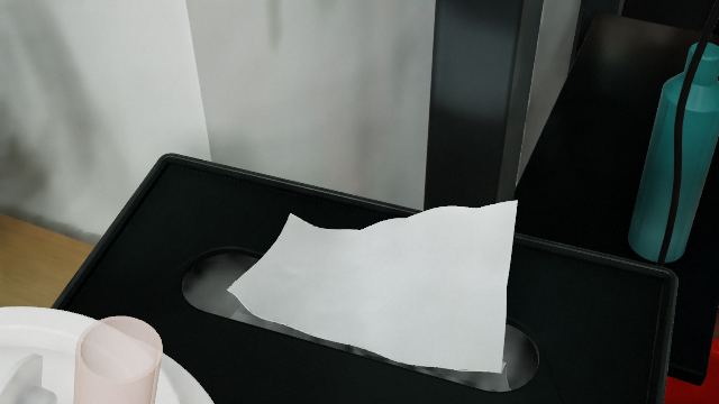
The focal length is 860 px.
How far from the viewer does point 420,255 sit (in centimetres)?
28.3

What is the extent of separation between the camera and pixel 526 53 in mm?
464

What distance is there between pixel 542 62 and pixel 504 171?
69.4 centimetres

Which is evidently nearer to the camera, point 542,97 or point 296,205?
point 296,205

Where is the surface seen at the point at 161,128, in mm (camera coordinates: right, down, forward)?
(-88, -33, 379)

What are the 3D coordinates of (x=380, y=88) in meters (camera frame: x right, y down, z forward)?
(0.014, -0.075, 0.565)

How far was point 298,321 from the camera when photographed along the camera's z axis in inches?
11.00

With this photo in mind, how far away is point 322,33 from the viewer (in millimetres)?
454

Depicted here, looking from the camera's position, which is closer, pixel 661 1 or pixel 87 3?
pixel 87 3

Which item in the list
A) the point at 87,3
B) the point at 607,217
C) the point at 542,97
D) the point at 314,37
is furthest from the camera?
the point at 542,97

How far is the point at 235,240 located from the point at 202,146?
8.0 centimetres

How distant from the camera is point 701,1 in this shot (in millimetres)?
1150

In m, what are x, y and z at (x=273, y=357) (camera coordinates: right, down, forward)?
(-0.027, 0.050, 0.274)

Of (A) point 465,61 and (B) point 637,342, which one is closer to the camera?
(B) point 637,342

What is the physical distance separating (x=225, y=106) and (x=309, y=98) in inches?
3.57

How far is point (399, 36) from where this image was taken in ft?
1.876

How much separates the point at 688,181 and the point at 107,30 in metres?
0.443

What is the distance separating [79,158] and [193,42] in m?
0.116

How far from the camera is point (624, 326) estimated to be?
0.281m

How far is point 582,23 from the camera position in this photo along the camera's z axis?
99.5 cm

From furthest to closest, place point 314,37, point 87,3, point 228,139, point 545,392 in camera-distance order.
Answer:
point 314,37 → point 228,139 → point 87,3 → point 545,392

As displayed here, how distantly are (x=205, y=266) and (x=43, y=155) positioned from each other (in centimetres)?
14.9

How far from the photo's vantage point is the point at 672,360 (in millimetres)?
614
